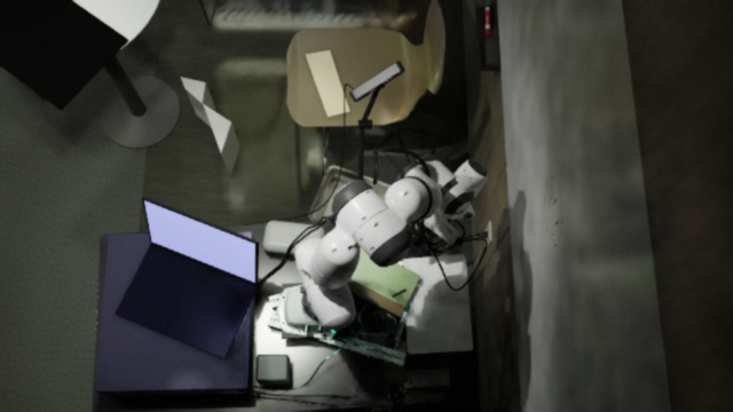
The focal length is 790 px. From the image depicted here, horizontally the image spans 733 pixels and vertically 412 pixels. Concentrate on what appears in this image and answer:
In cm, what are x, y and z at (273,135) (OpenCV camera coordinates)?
(-43.8, -33.0, 372.1)

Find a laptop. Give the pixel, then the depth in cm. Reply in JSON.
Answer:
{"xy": [196, 276], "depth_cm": 237.7}

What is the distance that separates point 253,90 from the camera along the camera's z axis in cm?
379.7

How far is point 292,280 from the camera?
8.252ft

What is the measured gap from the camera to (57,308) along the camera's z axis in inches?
135.65

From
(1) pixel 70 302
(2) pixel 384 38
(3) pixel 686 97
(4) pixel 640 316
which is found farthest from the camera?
(1) pixel 70 302

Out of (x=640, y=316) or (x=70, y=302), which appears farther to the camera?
(x=70, y=302)

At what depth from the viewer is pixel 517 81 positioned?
256.4 centimetres

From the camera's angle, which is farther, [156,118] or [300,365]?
[156,118]

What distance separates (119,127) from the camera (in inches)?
146.01

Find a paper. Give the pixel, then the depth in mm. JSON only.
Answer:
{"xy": [332, 85], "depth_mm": 2952}

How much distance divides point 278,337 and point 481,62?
1223 millimetres

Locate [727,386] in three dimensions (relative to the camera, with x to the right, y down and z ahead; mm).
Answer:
(497, 248, 1091)

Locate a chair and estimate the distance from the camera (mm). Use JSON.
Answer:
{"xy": [354, 70], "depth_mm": 2983}

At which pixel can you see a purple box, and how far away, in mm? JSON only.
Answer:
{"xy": [146, 369], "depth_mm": 2298}

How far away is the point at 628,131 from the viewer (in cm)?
149.7

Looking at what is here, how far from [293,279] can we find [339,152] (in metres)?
1.28

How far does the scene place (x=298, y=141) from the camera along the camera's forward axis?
12.182 ft

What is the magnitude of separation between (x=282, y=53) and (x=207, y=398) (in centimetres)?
198.5

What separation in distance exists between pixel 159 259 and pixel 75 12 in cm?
96.2

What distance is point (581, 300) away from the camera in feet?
5.94
